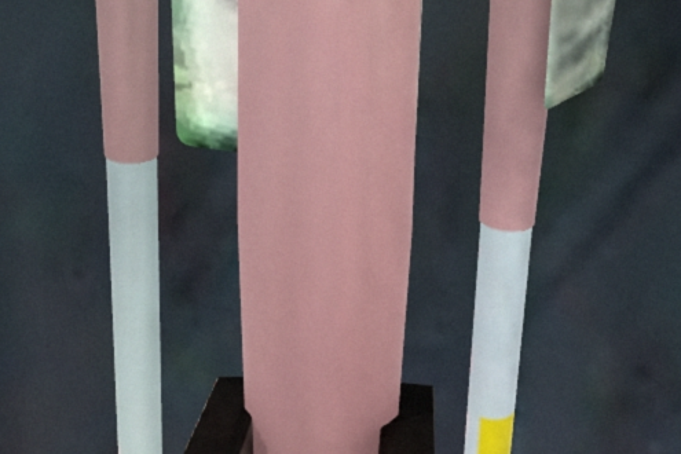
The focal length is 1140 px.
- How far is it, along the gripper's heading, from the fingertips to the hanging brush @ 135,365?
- Looks like 0.214 m.
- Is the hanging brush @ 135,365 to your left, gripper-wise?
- Yes.
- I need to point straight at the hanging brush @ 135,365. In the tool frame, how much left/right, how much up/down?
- Move the gripper 0.085 m left and 0.084 m down.
